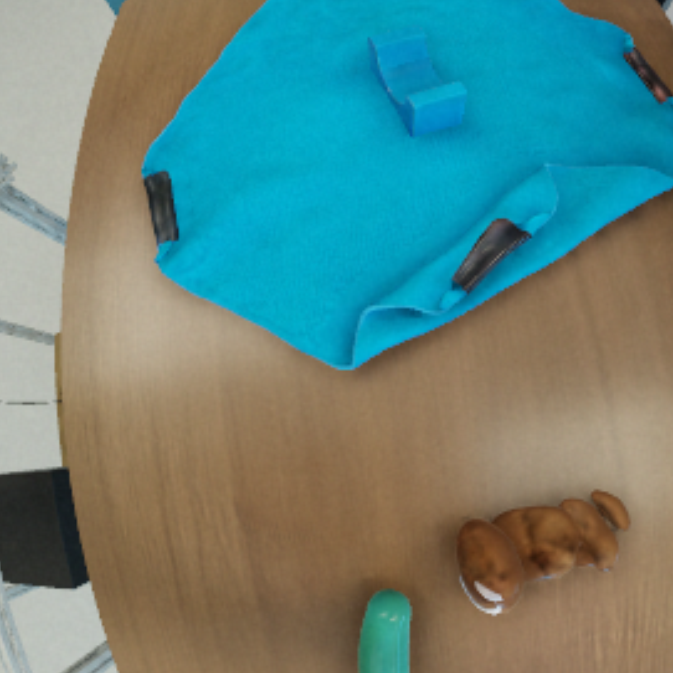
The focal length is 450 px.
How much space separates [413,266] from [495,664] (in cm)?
20.5

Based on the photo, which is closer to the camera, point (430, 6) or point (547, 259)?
point (547, 259)

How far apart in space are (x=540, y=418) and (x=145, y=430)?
19.9cm

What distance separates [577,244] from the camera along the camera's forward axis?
20.3 centimetres

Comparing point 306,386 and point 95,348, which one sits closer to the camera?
point 306,386

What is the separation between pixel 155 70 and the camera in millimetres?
270

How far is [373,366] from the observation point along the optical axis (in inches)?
8.27

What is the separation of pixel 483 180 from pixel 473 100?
0.185 feet

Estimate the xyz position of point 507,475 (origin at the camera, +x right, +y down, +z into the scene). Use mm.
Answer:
(79, 64, 192)

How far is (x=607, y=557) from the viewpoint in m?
0.153

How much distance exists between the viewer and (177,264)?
0.719ft

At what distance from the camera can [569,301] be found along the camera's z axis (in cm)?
20.3

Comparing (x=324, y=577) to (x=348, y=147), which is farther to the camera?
(x=348, y=147)

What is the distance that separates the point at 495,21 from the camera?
23.9 centimetres

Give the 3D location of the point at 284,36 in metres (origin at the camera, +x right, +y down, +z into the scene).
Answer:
(-0.042, -0.200, 0.257)

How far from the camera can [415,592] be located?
18.7cm

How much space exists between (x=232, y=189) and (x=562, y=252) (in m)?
0.174

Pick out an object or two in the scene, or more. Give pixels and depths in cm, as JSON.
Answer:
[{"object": "blue block", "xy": [411, 78], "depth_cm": 22.4}, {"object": "blue cloth", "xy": [363, 229], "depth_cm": 22.1}]
